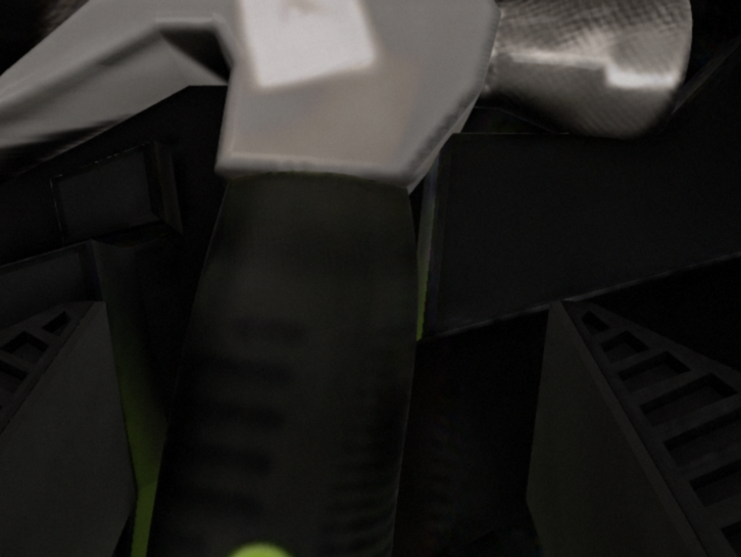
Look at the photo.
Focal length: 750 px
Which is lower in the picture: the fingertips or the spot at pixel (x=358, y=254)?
the fingertips
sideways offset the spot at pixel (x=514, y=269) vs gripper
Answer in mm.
right: 25 millimeters
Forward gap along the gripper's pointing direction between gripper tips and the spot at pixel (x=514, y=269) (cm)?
1.9 centimeters
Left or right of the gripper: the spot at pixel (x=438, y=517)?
right
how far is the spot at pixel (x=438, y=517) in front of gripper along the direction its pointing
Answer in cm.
1.2 centimeters
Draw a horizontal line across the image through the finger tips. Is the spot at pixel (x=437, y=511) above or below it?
below
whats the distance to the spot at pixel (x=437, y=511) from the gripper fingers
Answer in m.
0.034 meters
